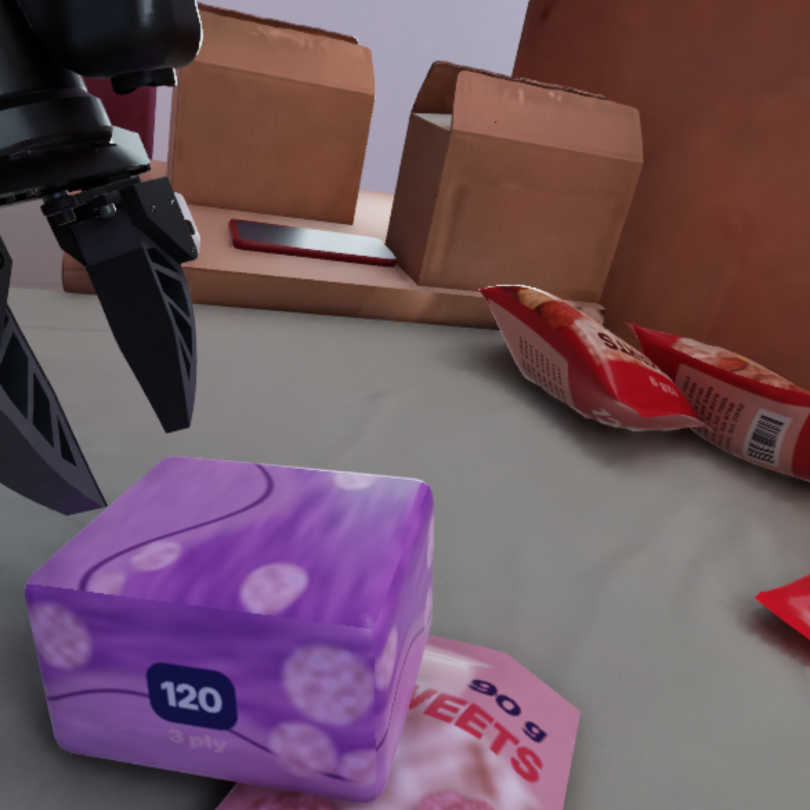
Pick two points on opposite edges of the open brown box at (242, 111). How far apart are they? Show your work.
True span: about 20.9 cm
Edge pixels: (171, 99), (368, 133)
Apparent span = sqrt((368 - 171)^2 + (133 - 99)^2) = 200 px
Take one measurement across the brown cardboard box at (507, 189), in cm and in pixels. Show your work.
True span: about 22.9 cm
Edge pixels: (399, 166), (627, 215)
Apparent span = sqrt((627 - 399)^2 + (215 - 166)^2) = 233 px
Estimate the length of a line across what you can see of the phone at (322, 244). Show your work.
True span: about 16.3 cm
Edge pixels: (229, 233), (393, 254)
Apparent span = sqrt((393 - 229)^2 + (254 - 233)^2) = 165 px
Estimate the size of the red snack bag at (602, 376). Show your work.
True span: about 18.5 cm
Edge pixels: (484, 298), (679, 428)
Apparent span = sqrt((679 - 484)^2 + (428 - 298)^2) = 234 px
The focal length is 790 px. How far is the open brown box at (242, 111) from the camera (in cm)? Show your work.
Depth = focal length * true span / apparent span = 790 * 20.9 / 200 = 82.6 cm
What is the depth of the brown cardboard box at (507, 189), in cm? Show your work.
Depth = focal length * true span / apparent span = 790 * 22.9 / 233 = 77.6 cm
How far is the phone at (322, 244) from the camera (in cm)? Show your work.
Depth = focal length * true span / apparent span = 790 * 16.3 / 165 = 78.0 cm
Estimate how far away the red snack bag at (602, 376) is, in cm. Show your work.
Depth = focal length * true span / apparent span = 790 * 18.5 / 234 = 62.5 cm
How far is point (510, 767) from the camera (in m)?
0.28
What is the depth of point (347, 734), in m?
0.24
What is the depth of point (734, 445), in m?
0.61
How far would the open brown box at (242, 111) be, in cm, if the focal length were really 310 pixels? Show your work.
Depth = focal length * true span / apparent span = 310 * 20.9 / 200 = 32.4 cm
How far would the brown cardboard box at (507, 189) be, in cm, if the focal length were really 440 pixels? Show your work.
Depth = focal length * true span / apparent span = 440 * 22.9 / 233 = 43.2 cm
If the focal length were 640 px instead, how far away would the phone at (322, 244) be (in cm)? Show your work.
Depth = focal length * true span / apparent span = 640 * 16.3 / 165 = 63.2 cm
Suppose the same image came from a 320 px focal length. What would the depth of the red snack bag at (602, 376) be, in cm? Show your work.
Depth = focal length * true span / apparent span = 320 * 18.5 / 234 = 25.3 cm
